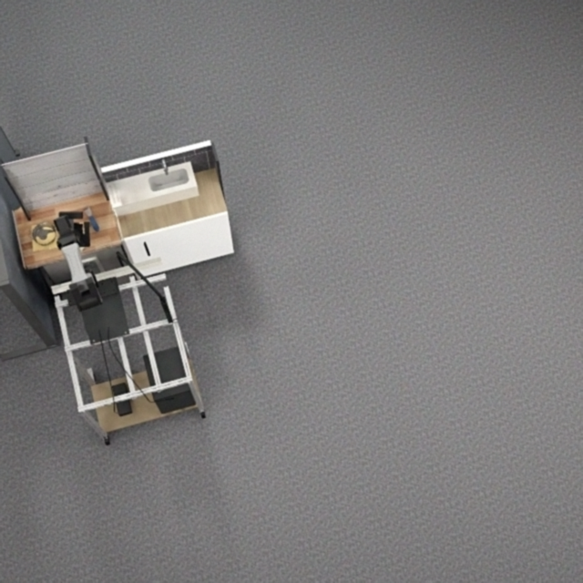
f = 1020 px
Query: camera to the spot at pixel x=234, y=262 distance pls
Answer in meters.
Result: 4.85
Query: depth of the spot at pixel x=308, y=188
Answer in meters.
Result: 4.97
Query: How far off is the spot at pixel x=105, y=300 from the spot at pixel x=255, y=6 (meters)?
Result: 2.01
Query: Which of the spot at pixel x=250, y=483 and the spot at pixel x=255, y=6 is at the front, depth-wise?
Result: spot at pixel x=250, y=483
Query: Depth to the spot at pixel x=105, y=300, please. Answer in meters.
Result: 4.14
Query: Between the spot at pixel x=234, y=262 and the spot at pixel x=250, y=483, how far is it (meters)?
Result: 1.05
Query: I'd like the distance from the camera to the spot at pixel x=288, y=579. Answer in meters.
Result: 4.36
